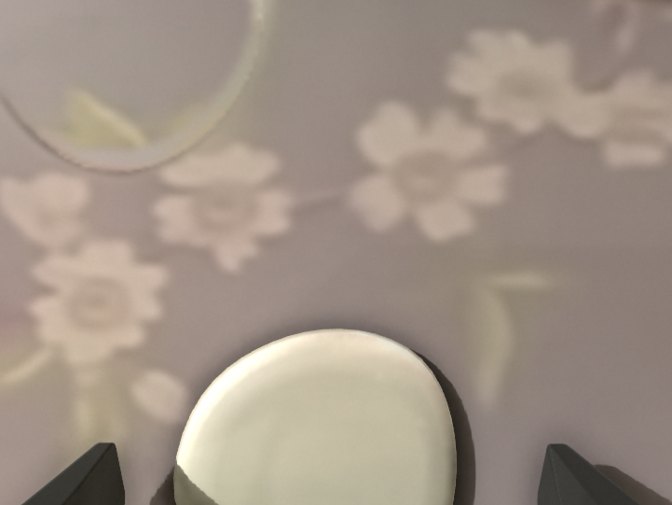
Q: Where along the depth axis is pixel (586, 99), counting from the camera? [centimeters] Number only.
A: 13.3
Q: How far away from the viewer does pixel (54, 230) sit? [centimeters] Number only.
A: 13.0
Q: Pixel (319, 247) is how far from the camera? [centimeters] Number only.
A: 13.1
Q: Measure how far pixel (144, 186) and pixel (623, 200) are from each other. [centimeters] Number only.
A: 9.0
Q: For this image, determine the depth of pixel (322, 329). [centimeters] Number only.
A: 12.7
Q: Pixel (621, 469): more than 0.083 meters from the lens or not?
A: Yes
